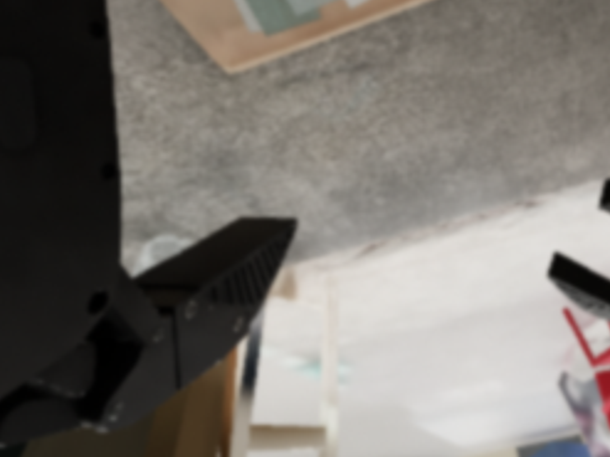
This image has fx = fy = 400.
<question>What's the distance to pixel (107, 144) from the camera position?</question>
<answer>around 8.2 centimetres</answer>
<question>Report the depth value at pixel (100, 65).</question>
<answer>around 7.8 centimetres</answer>
<question>Report the point-to-point distance between pixel (134, 332) and pixel (92, 436).</question>
<answer>around 150.6 centimetres</answer>
<question>how far away is pixel (65, 322) from the camera in this shot</question>
<answer>around 8.3 centimetres</answer>
<question>Estimate how far from the lens pixel (92, 436) is.</question>
<answer>around 147.6 centimetres</answer>
<question>How far from the camera would you say pixel (92, 411) is?</question>
<answer>around 11.6 centimetres</answer>
<question>What's the camera depth reading for pixel (75, 386)?</question>
<answer>around 11.2 centimetres</answer>
<question>What's the camera's distance to pixel (134, 332)?</question>
<answer>around 11.8 centimetres</answer>
